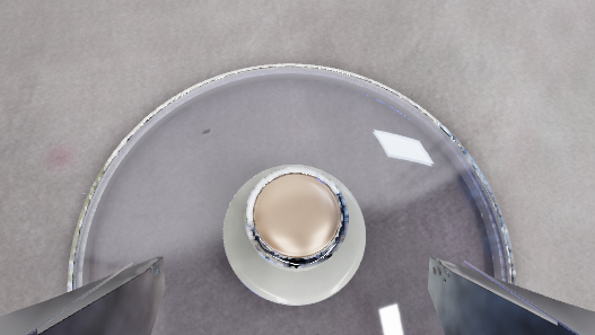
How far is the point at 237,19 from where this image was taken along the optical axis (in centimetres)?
30.4

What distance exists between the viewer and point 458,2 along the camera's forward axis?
32.0 centimetres

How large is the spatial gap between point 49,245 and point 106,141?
2.72 inches

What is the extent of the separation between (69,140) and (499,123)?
0.912ft

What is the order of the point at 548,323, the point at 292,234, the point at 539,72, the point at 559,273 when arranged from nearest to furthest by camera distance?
the point at 548,323
the point at 292,234
the point at 559,273
the point at 539,72

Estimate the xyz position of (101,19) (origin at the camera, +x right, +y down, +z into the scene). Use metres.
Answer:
(-0.145, -0.109, 0.299)

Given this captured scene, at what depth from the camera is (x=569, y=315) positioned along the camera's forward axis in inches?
3.15

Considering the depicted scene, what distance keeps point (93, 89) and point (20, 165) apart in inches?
2.56

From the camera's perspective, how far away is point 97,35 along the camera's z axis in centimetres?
29.3

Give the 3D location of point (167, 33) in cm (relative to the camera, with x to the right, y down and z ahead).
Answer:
(-9.5, -9.8, 29.7)

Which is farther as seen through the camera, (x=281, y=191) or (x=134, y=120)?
(x=134, y=120)

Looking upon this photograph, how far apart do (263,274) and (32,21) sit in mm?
257

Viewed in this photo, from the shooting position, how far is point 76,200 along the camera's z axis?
24.5 centimetres

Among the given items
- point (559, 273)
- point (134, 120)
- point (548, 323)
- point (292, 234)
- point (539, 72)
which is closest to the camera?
point (548, 323)

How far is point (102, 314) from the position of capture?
3.41 inches

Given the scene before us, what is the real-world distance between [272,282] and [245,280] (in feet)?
0.042

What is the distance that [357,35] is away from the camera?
0.994 feet

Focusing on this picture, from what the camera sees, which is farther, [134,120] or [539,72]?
[539,72]

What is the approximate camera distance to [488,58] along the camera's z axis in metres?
0.299

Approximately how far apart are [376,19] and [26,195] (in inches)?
10.33

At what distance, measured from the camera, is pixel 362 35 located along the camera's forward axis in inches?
11.93

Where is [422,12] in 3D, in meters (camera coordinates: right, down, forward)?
(0.094, -0.117, 0.314)

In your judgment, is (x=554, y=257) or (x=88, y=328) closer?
(x=88, y=328)
